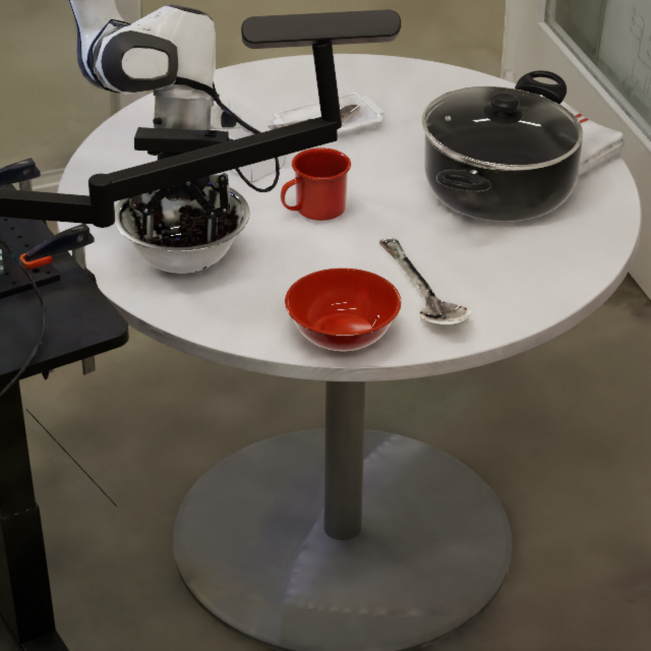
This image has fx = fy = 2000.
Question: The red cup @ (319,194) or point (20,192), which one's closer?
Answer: point (20,192)

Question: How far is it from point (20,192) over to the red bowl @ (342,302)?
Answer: 0.82 m

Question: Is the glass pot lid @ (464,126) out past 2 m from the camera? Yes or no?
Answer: yes

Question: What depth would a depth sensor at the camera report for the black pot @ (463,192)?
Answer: 3.06 m

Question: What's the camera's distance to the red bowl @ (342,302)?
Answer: 2.89 m

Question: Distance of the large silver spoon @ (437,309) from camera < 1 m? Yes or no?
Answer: no

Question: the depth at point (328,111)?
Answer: 2.22 m

